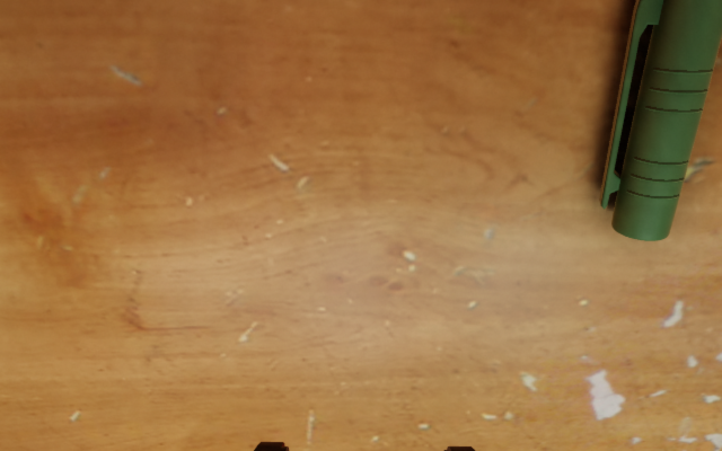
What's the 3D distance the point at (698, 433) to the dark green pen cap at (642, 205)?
9.7cm
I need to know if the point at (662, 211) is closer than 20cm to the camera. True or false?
true
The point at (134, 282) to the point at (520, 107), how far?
11.1cm
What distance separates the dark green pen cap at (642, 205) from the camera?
12.1cm
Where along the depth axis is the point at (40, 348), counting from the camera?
15.7cm
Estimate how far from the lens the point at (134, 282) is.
14.7cm
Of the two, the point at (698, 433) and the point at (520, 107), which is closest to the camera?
the point at (520, 107)
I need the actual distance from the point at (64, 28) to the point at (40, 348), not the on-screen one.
9.4cm
